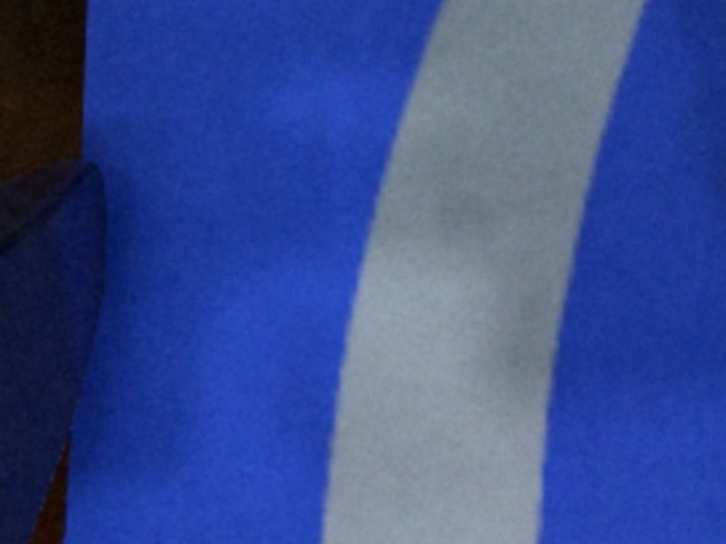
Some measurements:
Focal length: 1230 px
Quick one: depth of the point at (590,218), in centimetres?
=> The point at (590,218) sits 11.0 cm from the camera.
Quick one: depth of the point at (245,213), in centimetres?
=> The point at (245,213) sits 11.1 cm from the camera.
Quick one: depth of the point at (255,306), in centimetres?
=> The point at (255,306) sits 11.1 cm from the camera.
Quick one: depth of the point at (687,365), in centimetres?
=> The point at (687,365) sits 11.0 cm from the camera.
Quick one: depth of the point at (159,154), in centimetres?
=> The point at (159,154) sits 11.1 cm from the camera.
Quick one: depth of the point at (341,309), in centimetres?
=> The point at (341,309) sits 11.1 cm from the camera.
